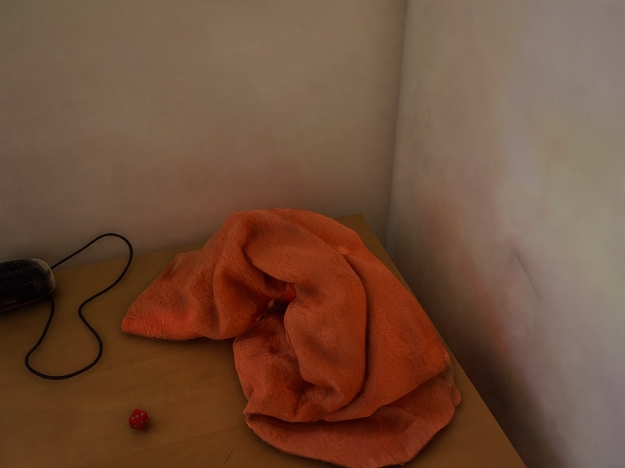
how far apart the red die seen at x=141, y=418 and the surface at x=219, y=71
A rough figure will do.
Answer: 0.44 meters
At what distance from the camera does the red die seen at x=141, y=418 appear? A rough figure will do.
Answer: 0.62 meters
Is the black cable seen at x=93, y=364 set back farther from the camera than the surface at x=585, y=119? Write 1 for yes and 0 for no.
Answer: 1
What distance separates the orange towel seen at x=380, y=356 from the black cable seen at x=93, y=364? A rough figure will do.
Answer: 0.33 meters
